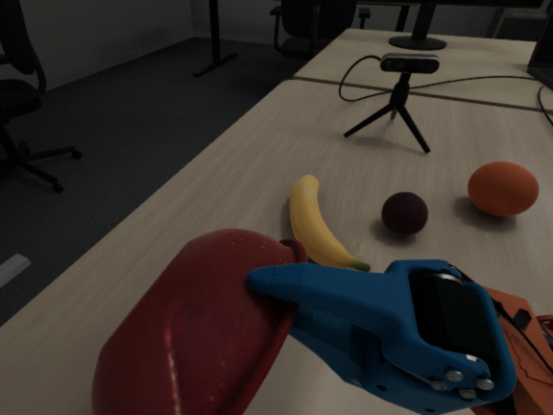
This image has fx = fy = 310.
What distance is the banana at column 321, row 251 from the camera at?
a. 35.6 cm b. 16.4 cm
Answer: a.
What distance is the dark purple plum at column 402, row 212 from the camera at?
a. 39.5 cm b. 55.6 cm c. 28.1 cm
Answer: a.
What distance is the orange fruit at column 505, row 192 from the camera at?
a. 6.9 cm b. 42.3 cm c. 12.6 cm d. 23.1 cm
Answer: b.
What distance is the point at column 164, row 175 from the camera at?
a. 90.1 cm b. 178.7 cm c. 45.4 cm d. 22.9 cm
Answer: b.
What distance is the point at column 211, row 411 from the camera at?
a. 5.5 cm b. 11.9 cm
Answer: b.
What distance is the point at column 84, row 187 from the camera at?
a. 77.1 cm b. 165.0 cm
Answer: b.
Is the camera closer to the point at column 30, row 322 than to the point at column 143, row 385?
a. No b. Yes
Answer: a.
What's the range from the camera to the point at column 208, row 390?
a. 21.4 cm b. 3.8 cm c. 6.7 cm d. 12.0 cm
Answer: d.
